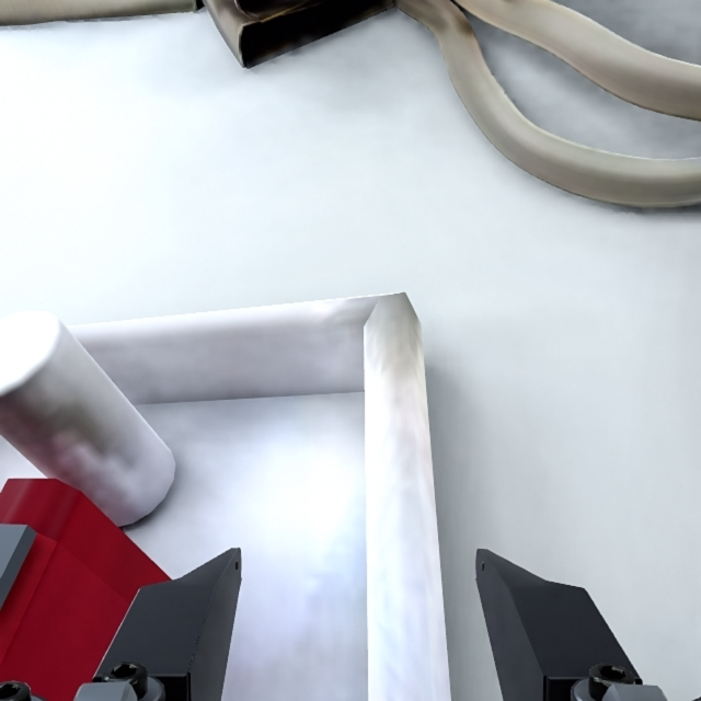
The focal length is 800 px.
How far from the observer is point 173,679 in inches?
4.08

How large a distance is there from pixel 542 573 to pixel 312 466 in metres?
0.08

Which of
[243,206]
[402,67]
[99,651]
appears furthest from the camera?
[402,67]

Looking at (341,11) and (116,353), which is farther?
(341,11)

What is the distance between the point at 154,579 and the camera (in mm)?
227

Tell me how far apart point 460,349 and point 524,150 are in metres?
0.10

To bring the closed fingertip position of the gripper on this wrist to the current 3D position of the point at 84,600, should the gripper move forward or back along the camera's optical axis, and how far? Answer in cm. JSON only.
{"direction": "forward", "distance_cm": 3.5}

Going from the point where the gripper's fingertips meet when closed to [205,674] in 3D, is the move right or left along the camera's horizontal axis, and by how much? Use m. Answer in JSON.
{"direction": "left", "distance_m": 0.023}

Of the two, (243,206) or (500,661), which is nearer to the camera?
(500,661)

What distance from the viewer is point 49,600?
0.19m

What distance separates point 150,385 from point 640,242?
0.19m

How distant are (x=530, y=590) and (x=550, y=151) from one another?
0.24 metres

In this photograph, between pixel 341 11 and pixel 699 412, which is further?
pixel 341 11

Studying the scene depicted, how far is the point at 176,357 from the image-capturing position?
0.29 meters

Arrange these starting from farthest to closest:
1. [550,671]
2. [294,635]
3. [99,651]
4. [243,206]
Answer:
[243,206] → [294,635] → [99,651] → [550,671]

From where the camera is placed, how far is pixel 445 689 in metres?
0.19

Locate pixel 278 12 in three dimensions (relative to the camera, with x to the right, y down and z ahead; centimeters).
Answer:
(-4.1, -19.5, 46.3)

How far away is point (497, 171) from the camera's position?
0.35 meters

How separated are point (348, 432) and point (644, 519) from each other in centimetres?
9.9

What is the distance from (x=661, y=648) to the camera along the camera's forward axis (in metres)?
0.20

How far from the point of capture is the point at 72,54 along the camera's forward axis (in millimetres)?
602

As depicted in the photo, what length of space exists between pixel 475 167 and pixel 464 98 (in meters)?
0.05

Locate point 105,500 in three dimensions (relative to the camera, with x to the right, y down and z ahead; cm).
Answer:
(-8.0, 4.9, 26.3)

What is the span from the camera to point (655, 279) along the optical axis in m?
0.28

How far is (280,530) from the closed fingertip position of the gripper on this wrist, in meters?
0.10

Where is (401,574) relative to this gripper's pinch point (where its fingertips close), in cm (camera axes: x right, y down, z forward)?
(1.0, 1.0, 3.2)

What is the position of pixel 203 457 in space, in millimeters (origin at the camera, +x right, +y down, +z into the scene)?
(-53, 38, 288)
